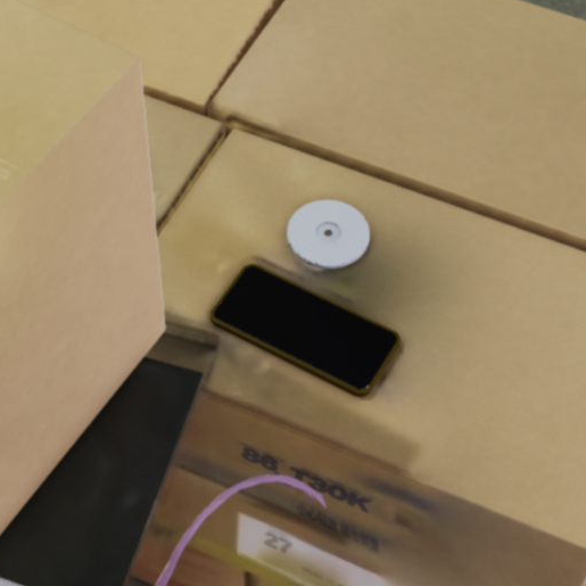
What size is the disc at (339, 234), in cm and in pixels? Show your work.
Actual size ~ 8.0 cm
Endpoints: (286, 234), (369, 234)
Size in the image = 369 - 286 = 83 px
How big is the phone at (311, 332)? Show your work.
Actual size ~ 16.7 cm
Endpoints: (226, 289), (385, 369)
Size in the image = sqrt((385 - 226)**2 + (369 - 289)**2) = 178 px
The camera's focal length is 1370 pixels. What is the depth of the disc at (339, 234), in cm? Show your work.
Distance from the camera = focal length * actual size / size in the image = 1370 * 8.0 / 83 = 132.0 cm
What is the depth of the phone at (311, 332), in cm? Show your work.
Distance from the camera = focal length * actual size / size in the image = 1370 * 16.7 / 178 = 128.5 cm
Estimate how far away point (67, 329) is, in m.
1.008
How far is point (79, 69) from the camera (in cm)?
90.8
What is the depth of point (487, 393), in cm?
122.6
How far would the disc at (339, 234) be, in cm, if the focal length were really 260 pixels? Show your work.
Distance from the camera = focal length * actual size / size in the image = 260 * 8.0 / 83 = 25.1 cm
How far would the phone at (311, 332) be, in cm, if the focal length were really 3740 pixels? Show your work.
Distance from the camera = focal length * actual size / size in the image = 3740 * 16.7 / 178 = 350.9 cm
